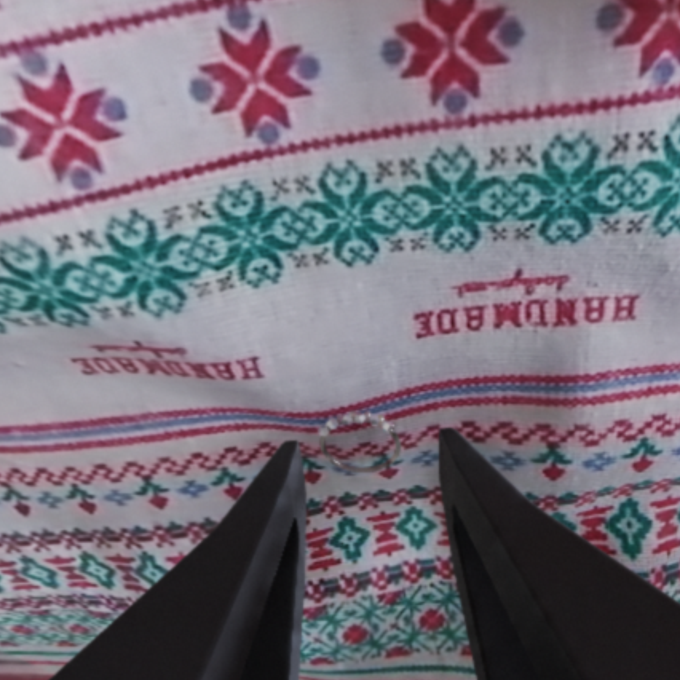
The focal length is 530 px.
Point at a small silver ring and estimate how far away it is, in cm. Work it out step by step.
Position in the image: (388, 425)
Edge pixels: (319, 441), (400, 441)
Span in pixels = 400 − 319 = 81 px
True span ≈ 1.8 cm
Distance from the camera = focal length × true span ÷ span in pixels = 530 × 1.8 ÷ 81 = 11.8 cm
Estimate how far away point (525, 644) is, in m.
0.06
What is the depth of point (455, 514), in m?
0.10
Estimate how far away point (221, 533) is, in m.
0.07
